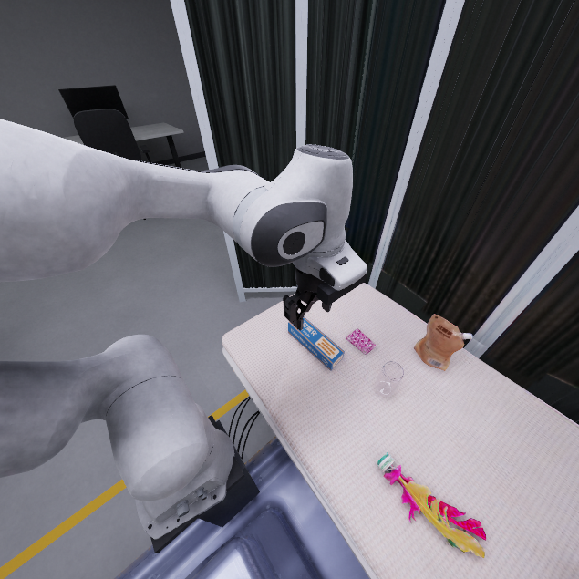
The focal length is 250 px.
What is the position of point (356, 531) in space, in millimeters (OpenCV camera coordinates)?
(143, 504, 525)

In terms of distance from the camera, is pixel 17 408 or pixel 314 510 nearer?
pixel 17 408

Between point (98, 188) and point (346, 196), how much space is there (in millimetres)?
267

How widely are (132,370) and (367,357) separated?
26.49 inches

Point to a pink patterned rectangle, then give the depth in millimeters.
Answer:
(356, 341), 857 millimeters

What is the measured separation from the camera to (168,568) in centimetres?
73.2

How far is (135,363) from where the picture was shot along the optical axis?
14.38 inches

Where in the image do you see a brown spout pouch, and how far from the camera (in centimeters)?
(438, 354), 74.3 centimeters

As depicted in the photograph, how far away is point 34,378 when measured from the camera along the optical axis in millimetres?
258

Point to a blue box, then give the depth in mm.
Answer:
(321, 344), 815 mm

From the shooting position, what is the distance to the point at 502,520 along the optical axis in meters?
0.531

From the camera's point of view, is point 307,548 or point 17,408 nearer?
point 17,408

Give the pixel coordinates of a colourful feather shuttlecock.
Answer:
(466, 542)

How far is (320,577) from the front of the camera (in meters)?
0.708

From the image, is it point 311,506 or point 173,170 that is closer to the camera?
point 173,170

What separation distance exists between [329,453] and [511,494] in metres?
0.406

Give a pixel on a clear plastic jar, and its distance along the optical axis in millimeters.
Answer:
[387,385], 676 millimeters

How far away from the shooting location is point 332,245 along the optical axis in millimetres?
376

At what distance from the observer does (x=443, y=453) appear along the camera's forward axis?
0.620 m

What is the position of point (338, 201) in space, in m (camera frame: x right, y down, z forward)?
(0.066, -0.115, 0.328)

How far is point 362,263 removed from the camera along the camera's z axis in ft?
1.286

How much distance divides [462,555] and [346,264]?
2.064 feet
